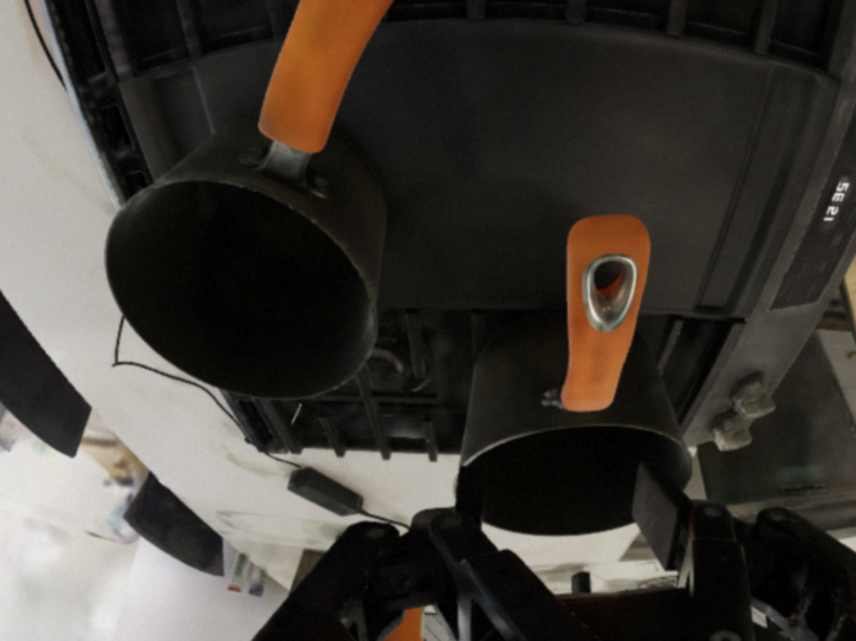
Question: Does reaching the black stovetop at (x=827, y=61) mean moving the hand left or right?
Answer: Right, no doubt.

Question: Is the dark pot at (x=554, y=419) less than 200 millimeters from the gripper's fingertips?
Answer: Yes

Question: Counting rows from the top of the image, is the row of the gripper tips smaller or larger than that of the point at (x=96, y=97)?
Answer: The row number is larger for the gripper tips.

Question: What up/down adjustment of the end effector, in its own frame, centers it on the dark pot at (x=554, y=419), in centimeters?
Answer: It's 2.1 centimeters down in the gripper's frame.

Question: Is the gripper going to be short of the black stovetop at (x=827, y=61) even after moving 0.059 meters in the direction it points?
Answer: Yes

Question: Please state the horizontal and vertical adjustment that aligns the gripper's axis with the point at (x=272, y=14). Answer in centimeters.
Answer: You'd move 14.8 centimeters left and 23.3 centimeters up.

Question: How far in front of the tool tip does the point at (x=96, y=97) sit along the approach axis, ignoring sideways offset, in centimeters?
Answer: That'd be 12.9 centimeters.

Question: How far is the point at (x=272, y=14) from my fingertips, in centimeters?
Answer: 29.5 centimeters.

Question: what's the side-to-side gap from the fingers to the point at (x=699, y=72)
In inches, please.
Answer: Maybe 4.3 inches right.

